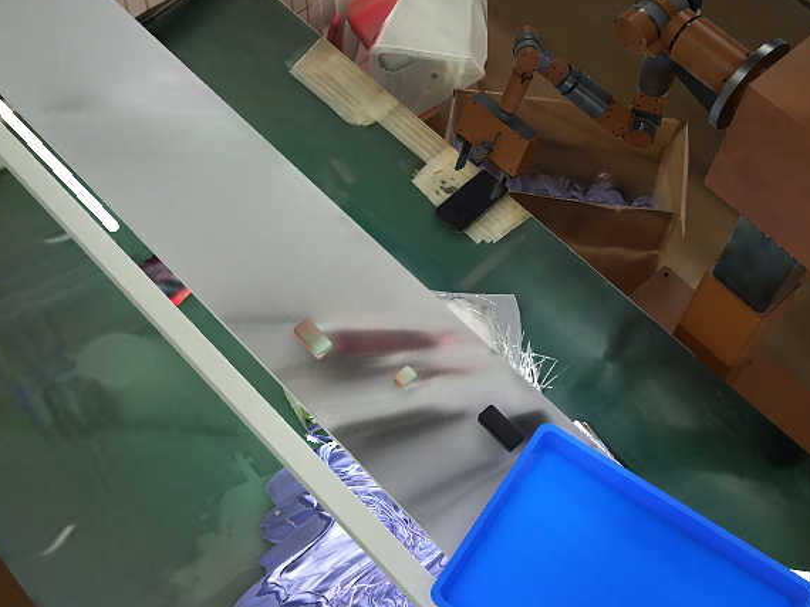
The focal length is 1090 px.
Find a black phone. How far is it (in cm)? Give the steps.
Pixel: (472, 199)
Endpoints: (459, 187), (484, 216)
Apparent span = √((484 − 459)² + (216 − 187)²) = 38 px
True span ≈ 8.3 cm
Depth = focal length × true span / apparent span = 1090 × 8.3 / 38 = 238.1 cm
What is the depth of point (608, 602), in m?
1.458
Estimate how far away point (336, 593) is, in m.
1.797
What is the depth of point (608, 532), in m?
1.505
